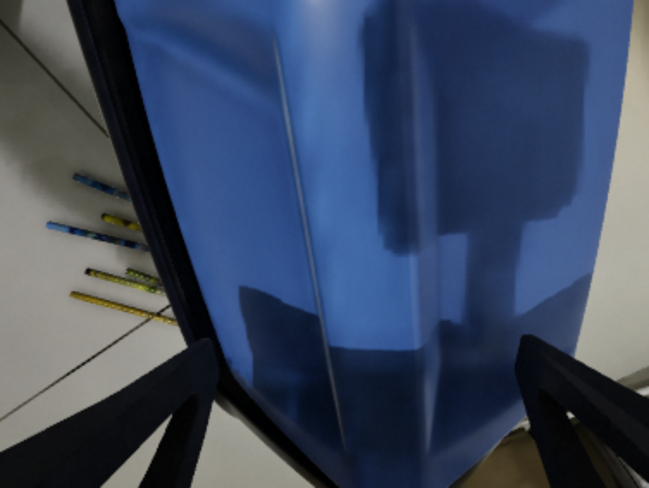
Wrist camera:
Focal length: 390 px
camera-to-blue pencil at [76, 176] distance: 14.9 in
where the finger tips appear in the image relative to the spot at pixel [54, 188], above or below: Below
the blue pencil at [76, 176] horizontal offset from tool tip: 10.8 in left
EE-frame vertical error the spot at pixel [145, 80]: 2.8 in up
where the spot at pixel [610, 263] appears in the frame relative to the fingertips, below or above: Above
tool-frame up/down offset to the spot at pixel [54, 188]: 2.0 in down
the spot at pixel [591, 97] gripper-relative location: 2.4 in right, 2.7 in up and 1.0 in forward
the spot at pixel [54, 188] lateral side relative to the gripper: Left
